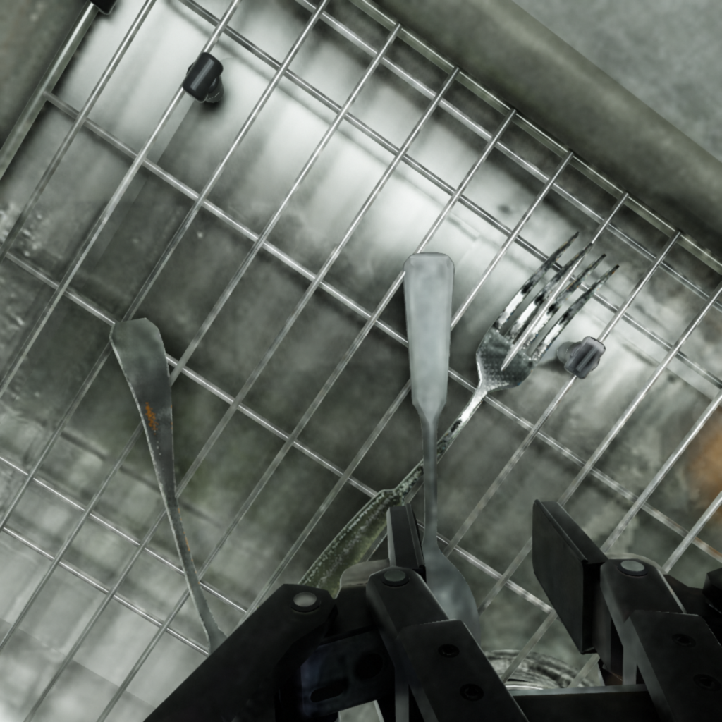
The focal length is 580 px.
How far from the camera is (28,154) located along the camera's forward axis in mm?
232

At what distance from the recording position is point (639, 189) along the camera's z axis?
0.753 ft

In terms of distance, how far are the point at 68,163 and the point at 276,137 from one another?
0.283 ft

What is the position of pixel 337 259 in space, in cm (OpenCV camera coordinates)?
(-1.0, -4.4, 24.7)

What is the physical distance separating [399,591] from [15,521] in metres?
0.23

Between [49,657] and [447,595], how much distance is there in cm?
19.2

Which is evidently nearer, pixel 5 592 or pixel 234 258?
pixel 234 258

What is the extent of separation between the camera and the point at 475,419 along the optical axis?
25.9cm

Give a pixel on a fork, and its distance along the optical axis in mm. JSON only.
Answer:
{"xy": [491, 341], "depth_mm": 230}

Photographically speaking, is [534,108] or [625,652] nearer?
[625,652]

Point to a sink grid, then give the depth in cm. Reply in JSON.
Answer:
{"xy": [196, 80], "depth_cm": 21.3}

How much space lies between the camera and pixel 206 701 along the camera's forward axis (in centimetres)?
8.5

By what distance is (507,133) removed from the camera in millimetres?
232

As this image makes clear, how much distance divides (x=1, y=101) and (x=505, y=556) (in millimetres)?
284

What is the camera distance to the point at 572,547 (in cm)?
13.1

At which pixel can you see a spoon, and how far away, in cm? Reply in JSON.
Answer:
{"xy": [432, 326], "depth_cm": 22.5}

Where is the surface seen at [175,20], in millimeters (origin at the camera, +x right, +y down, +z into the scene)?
(-73, -135, 229)

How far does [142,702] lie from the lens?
0.914 ft

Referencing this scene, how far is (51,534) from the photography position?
26.7 centimetres

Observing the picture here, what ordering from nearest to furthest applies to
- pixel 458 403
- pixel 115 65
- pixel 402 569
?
pixel 402 569 < pixel 115 65 < pixel 458 403
